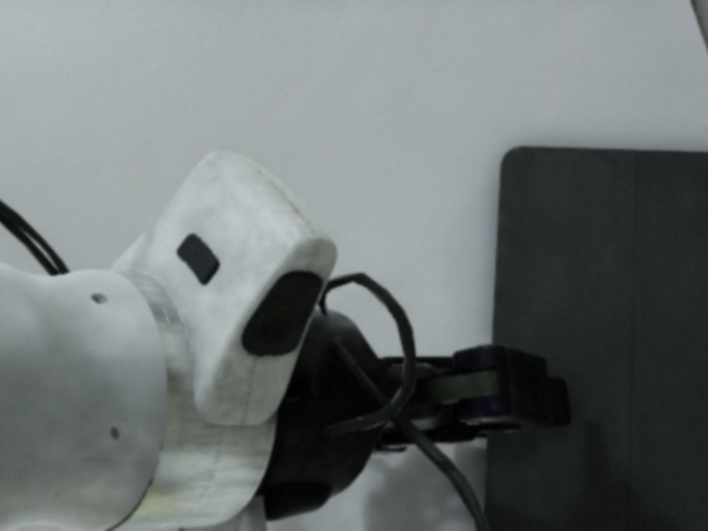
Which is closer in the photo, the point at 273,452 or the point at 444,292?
the point at 273,452

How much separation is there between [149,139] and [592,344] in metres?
0.252

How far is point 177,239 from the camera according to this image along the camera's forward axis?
16.60 inches

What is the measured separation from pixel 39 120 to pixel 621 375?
0.330 metres

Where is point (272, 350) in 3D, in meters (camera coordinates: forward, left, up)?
(0.404, 0.027, -0.027)

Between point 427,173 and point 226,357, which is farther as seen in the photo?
point 427,173

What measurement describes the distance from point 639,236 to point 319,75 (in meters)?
0.186

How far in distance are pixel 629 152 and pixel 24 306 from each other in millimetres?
335

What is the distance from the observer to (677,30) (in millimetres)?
630

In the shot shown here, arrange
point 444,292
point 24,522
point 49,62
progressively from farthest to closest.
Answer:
1. point 49,62
2. point 444,292
3. point 24,522

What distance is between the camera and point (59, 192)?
651 mm

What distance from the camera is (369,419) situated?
40.7 cm

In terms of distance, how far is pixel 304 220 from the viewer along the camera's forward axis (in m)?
0.401

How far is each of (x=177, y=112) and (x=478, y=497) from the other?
0.826 feet

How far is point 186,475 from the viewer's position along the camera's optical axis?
399 millimetres

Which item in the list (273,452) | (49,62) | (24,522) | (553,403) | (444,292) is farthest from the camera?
(49,62)

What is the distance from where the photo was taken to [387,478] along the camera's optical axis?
0.597 metres

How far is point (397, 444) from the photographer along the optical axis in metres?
0.490

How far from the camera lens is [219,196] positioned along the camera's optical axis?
0.416 m

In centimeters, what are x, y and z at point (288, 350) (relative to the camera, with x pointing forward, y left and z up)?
(40.8, 2.2, -2.8)

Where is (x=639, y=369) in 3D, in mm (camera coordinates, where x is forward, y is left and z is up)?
(577, -133, -49)

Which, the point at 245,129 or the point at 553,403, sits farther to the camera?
the point at 245,129

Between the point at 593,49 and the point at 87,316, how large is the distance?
1.132ft
